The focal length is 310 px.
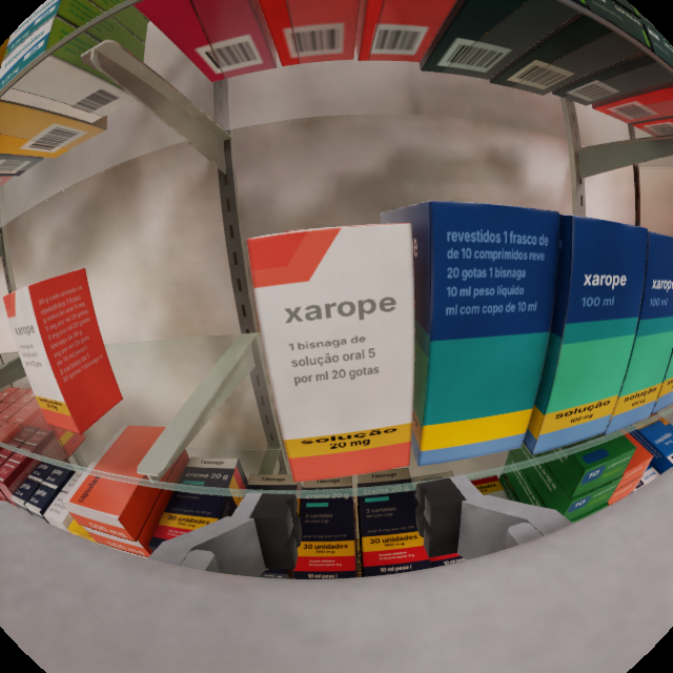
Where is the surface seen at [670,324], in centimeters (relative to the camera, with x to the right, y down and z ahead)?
(20.9, -0.8, 10.9)

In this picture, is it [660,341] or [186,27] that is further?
[660,341]

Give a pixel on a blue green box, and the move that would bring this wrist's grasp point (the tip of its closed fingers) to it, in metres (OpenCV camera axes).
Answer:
(588, 340), offset (0.116, -0.051, 0.030)

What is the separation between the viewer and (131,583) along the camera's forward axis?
2.7 cm

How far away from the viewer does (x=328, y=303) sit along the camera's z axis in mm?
113

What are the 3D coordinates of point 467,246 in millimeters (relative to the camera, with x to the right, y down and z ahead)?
(51, -35, 107)

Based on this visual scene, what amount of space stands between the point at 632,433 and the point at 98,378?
59.3 cm

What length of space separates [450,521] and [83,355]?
254 millimetres

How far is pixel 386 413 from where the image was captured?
0.133m

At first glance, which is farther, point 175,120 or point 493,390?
point 175,120

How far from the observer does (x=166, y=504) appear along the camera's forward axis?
8.35 inches

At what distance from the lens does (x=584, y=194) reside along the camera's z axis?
0.311 meters

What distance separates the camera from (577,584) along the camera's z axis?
0.067ft

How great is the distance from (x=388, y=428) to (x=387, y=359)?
0.036 meters

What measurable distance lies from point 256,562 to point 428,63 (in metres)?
0.296

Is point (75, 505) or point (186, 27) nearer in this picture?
point (186, 27)

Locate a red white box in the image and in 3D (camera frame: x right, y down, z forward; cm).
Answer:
(61,341), at (-19.9, 0.3, 15.9)

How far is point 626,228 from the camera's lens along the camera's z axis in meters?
0.093

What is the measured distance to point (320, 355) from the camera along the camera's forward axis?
120 millimetres
